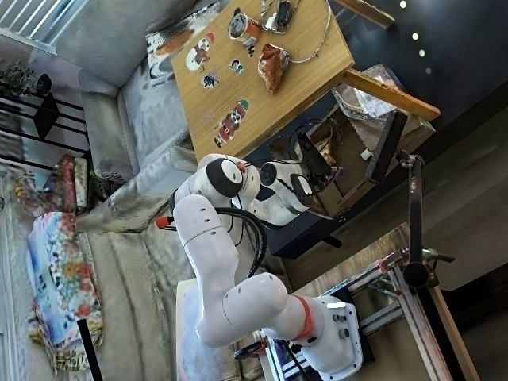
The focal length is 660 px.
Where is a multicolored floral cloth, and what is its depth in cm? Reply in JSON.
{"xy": [70, 272], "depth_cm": 291.2}
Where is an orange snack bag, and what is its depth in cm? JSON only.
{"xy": [270, 65], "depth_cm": 182.1}
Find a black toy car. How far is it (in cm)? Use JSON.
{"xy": [285, 7], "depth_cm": 189.7}
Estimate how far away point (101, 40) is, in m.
3.282
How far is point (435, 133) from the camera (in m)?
2.119
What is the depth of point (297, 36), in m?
1.873
